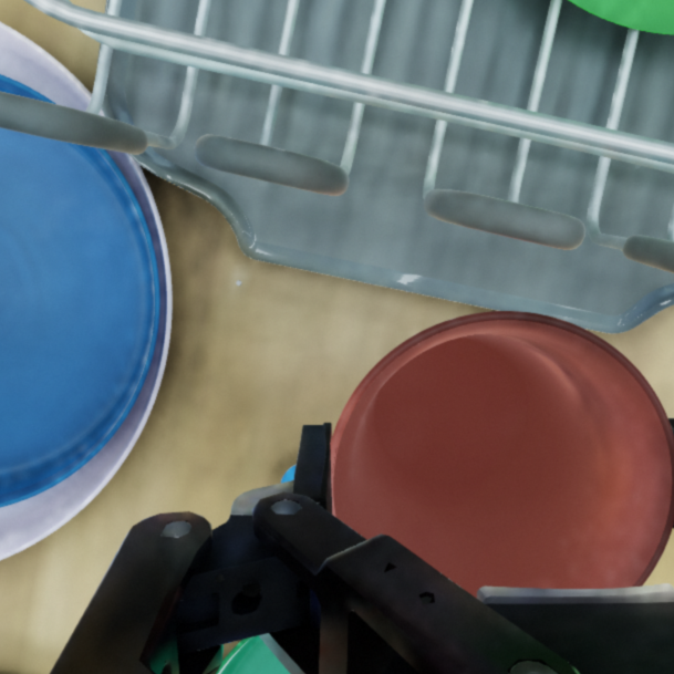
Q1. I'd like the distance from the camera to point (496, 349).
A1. about 219 mm

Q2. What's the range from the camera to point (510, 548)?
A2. about 182 mm

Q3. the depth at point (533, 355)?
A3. about 185 mm

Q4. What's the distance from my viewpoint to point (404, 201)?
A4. about 266 mm

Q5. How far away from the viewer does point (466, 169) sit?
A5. about 263 mm

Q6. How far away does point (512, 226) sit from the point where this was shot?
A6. about 145 mm

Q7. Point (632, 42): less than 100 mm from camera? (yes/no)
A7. no

